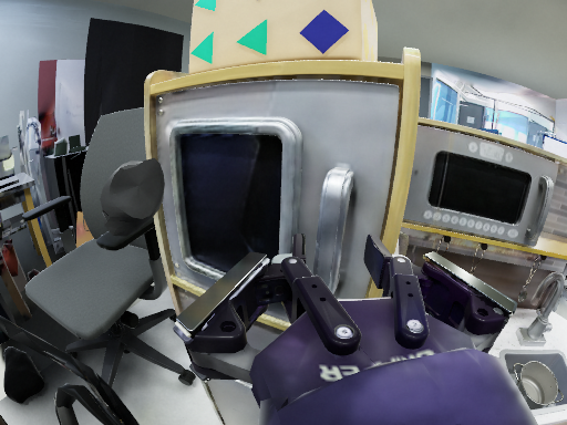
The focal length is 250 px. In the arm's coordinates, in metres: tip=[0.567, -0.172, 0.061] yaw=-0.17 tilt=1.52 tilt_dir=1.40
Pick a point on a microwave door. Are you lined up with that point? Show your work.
Microwave door: at (463, 200)
Going straight down, the gripper lands at: (327, 289)
Offset right in the image: about 0.258 m
Offset up in the image: about 0.181 m
Image right, in the arm's axes = (cos(yaw), sin(yaw)) = (cos(-0.17), sin(-0.17)) = (0.986, -0.169)
Image up, in the arm's axes = (-sin(yaw), cos(yaw)) = (0.169, 0.986)
Move = offset right * image right + offset up * image up = 0.258 * (0.986, -0.169) + 0.181 * (0.169, 0.986) = (0.285, 0.135) m
New position = tip + move = (0.567, -0.172) + (0.285, 0.135) = (0.852, -0.037) m
Distance to move = sqrt(0.285^2 + 0.135^2) = 0.315 m
Lined up (within 0.02 m)? 0.315 >= 0.02, so no
